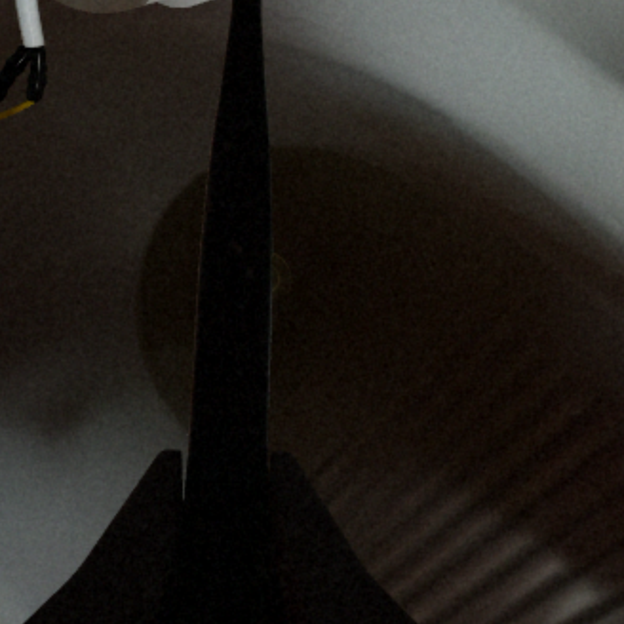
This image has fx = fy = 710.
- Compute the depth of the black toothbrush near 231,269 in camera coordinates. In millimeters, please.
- The black toothbrush near 231,269 lies at roughly 109 millimetres from the camera.
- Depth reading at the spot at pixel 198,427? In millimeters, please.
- From where the picture was taken, the spot at pixel 198,427 is about 105 millimetres away.
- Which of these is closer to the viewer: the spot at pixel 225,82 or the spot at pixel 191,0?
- Between the spot at pixel 191,0 and the spot at pixel 225,82, the nearer to the camera turns out to be the spot at pixel 225,82.
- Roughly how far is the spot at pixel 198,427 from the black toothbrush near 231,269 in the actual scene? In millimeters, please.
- The vector from the spot at pixel 198,427 to the black toothbrush near 231,269 has a length of 24 millimetres.
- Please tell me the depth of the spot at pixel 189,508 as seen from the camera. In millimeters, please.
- From where the picture was taken, the spot at pixel 189,508 is about 103 millimetres away.
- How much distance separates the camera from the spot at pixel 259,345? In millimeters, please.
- The camera sees the spot at pixel 259,345 at a depth of 108 millimetres.
